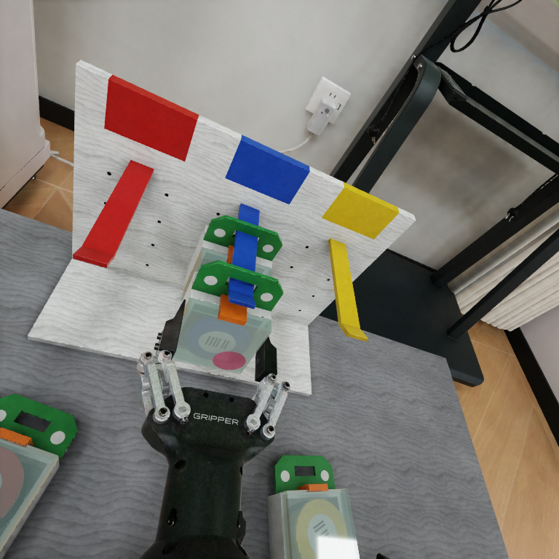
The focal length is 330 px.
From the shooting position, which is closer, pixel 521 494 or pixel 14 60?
pixel 14 60

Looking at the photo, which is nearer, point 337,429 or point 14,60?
point 337,429

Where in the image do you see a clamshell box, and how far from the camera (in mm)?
(322,530), 329 mm

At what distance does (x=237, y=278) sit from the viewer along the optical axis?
0.281m

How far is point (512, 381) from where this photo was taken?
1.195 m

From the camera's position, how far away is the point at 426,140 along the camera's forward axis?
92.9 cm

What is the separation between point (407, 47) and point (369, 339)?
26.86 inches

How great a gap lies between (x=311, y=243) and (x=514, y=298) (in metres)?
1.149

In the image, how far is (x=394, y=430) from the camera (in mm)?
499

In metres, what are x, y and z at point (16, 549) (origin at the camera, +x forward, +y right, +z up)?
(0.265, -0.210, -0.215)

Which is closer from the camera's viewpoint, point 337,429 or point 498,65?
point 337,429

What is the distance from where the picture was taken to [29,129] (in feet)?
2.134

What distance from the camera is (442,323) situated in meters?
1.045

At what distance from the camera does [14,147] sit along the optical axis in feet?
2.036

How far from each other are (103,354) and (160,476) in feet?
0.477

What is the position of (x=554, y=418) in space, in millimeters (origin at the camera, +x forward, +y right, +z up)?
(1124, 932, -472)

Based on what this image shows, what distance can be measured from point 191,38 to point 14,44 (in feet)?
1.252

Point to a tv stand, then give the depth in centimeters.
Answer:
(415, 306), 103.4 centimeters

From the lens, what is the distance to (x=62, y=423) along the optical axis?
30.6cm
